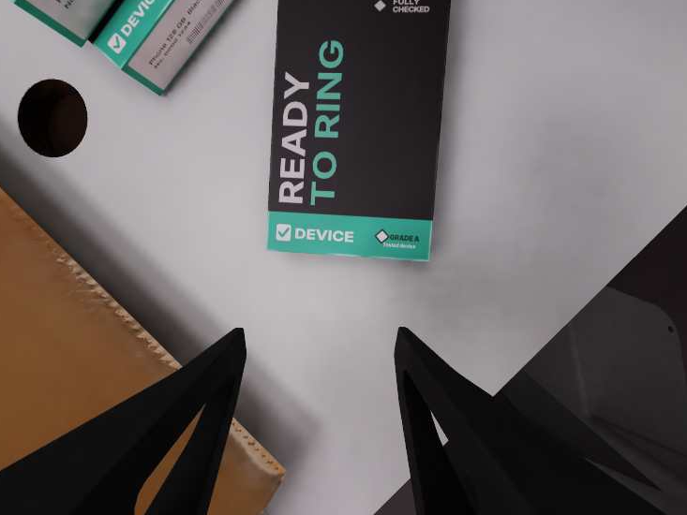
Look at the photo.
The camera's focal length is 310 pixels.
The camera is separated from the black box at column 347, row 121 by 0.19 metres.
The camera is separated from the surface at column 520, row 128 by 0.22 metres.
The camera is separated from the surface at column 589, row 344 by 0.51 metres.
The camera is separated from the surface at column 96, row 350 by 0.19 metres.
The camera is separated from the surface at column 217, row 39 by 0.23 metres.
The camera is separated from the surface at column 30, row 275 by 0.19 metres.
